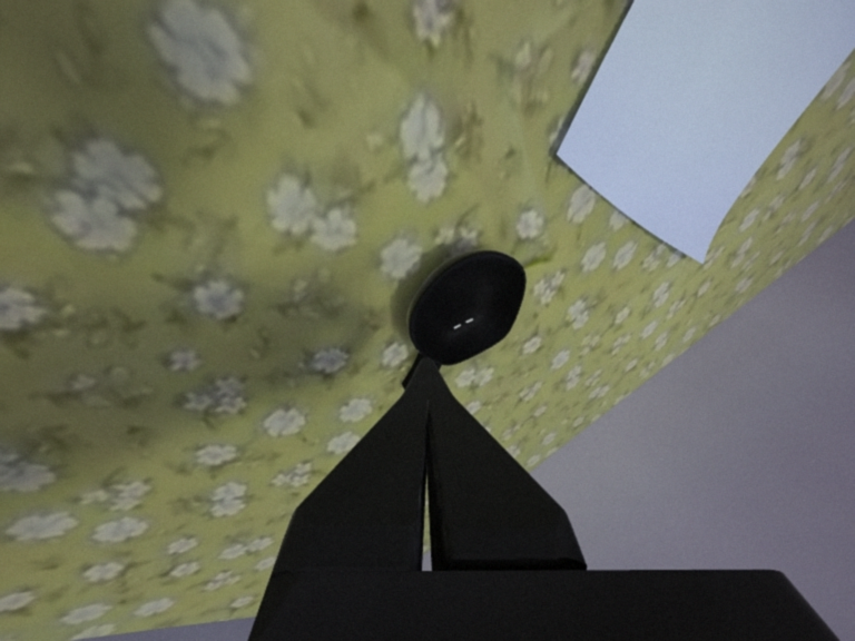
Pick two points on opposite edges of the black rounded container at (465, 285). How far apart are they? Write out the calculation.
True size ≈ 7.2 cm
Edge pixels: (408, 334), (525, 275)
Apparent size = √((525 − 408)² + (334 − 275)²) = 131 px
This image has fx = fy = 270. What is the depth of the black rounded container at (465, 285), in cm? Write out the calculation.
Distance = focal length × true size / apparent size = 270 × 7.2 / 131 = 14.8 cm
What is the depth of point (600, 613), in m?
0.033
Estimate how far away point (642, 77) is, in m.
0.136
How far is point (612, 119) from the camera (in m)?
0.141
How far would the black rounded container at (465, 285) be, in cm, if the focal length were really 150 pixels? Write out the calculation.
Distance = focal length × true size / apparent size = 150 × 7.2 / 131 = 8.2 cm
